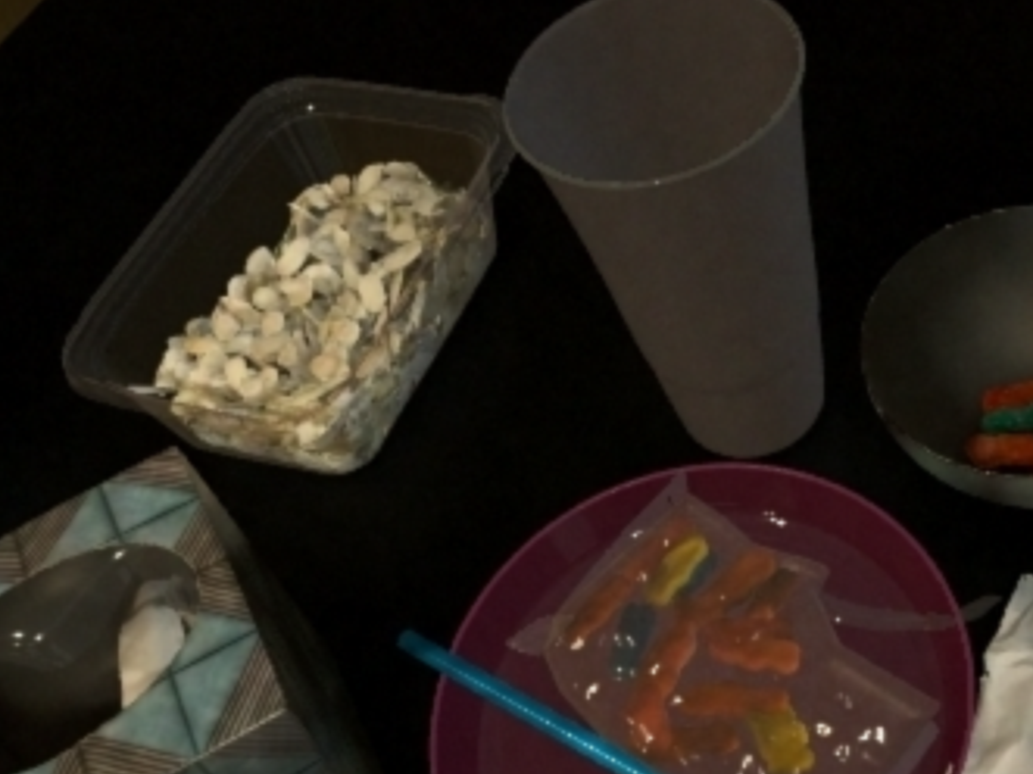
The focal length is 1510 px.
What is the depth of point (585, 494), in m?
0.600
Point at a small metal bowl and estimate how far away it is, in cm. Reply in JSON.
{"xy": [1009, 266], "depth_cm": 58.2}
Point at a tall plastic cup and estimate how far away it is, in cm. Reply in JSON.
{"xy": [663, 226], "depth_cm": 46.9}
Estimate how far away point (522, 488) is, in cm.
60.8
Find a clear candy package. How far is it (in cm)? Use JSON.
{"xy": [656, 669], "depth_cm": 51.6}
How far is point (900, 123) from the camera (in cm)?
69.5
